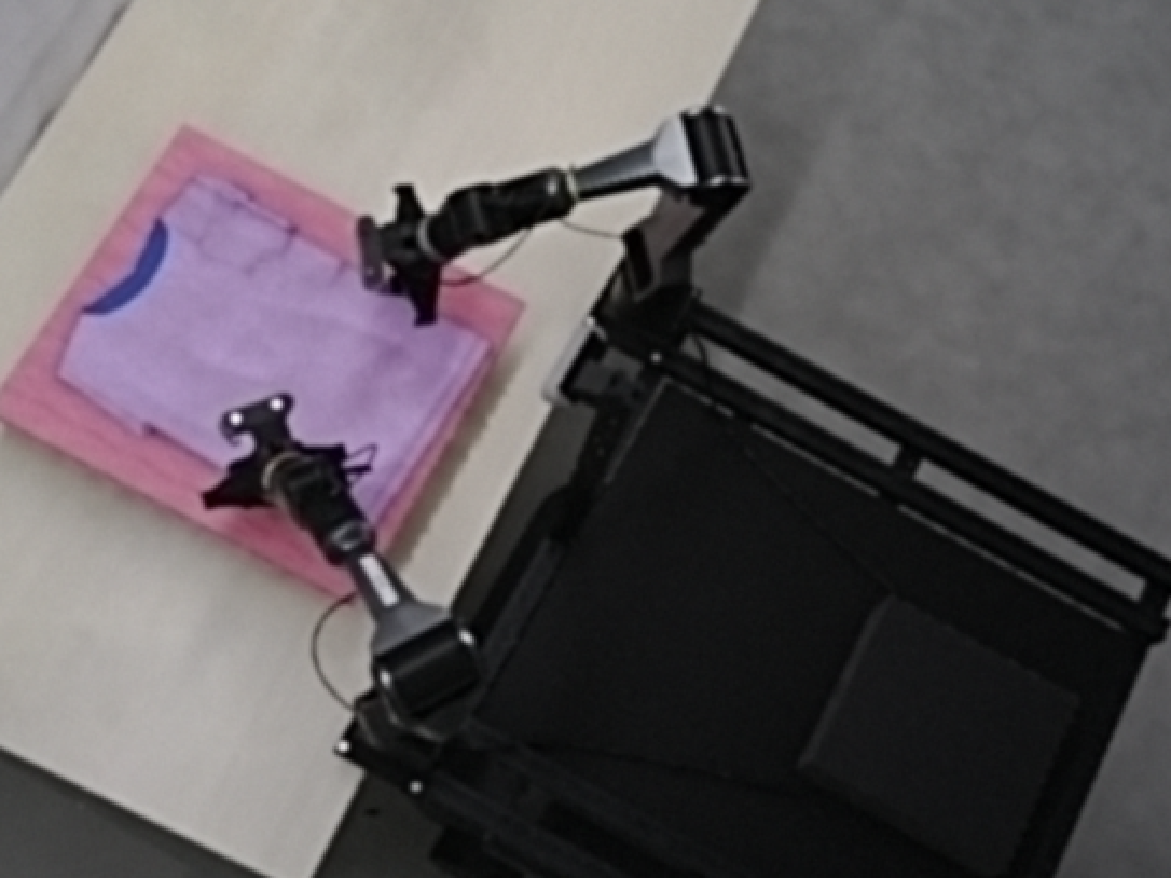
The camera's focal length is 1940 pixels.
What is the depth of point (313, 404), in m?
2.250
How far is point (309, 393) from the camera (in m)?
2.253
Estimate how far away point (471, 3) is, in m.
2.591
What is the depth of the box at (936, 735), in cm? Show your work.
Actual size ≈ 26.7 cm
Endpoints: (838, 681), (1039, 792)
Size in pixels = √((1039 − 838)² + (792 − 681)²) = 230 px
Distance from the camera = focal length × actual size / size in pixels = 1940 × 26.7 / 230 = 225.2 cm
